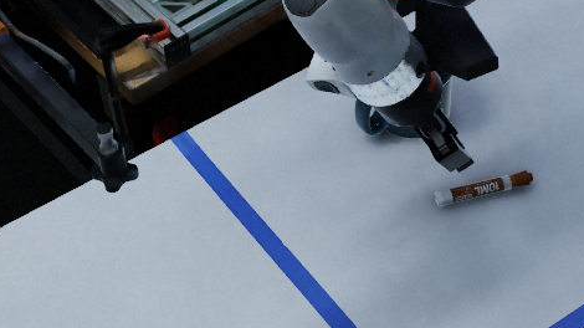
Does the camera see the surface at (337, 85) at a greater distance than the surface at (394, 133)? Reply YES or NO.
NO

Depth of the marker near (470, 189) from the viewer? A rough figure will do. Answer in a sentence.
Its depth is about 148 cm.

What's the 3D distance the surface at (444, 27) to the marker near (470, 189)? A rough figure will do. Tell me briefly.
About 26 cm apart.

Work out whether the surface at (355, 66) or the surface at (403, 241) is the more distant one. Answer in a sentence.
The surface at (403, 241) is further.

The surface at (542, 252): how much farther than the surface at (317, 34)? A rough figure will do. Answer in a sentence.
It's 25 cm farther away.

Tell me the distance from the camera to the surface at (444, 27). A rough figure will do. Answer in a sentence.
That's 129 cm.

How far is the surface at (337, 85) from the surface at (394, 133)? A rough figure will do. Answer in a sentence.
That's roughly 28 cm.

